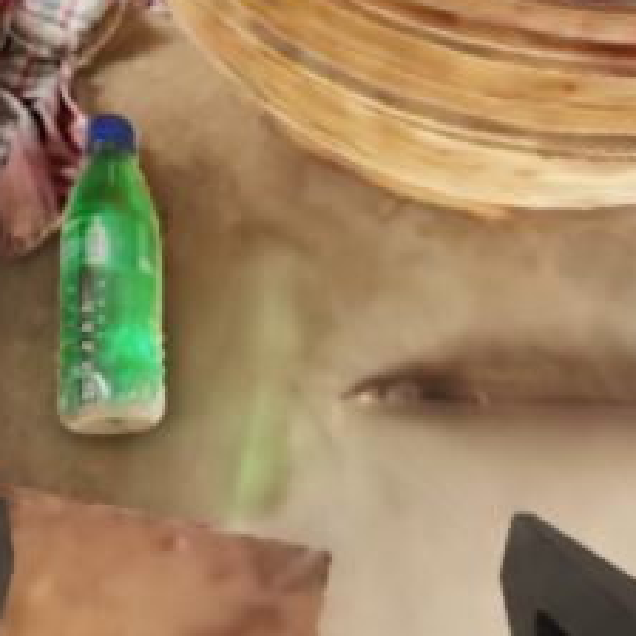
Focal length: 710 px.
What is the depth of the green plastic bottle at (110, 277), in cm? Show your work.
Actual span ~ 16.4 cm
Edge pixels: (110, 139), (110, 434)
Apparent span = 434 - 139 = 295 px
Depth = focal length * actual span / apparent span = 710 * 16.4 / 295 = 39.5 cm
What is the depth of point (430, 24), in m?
0.282
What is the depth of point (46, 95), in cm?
45.0
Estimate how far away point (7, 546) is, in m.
0.112
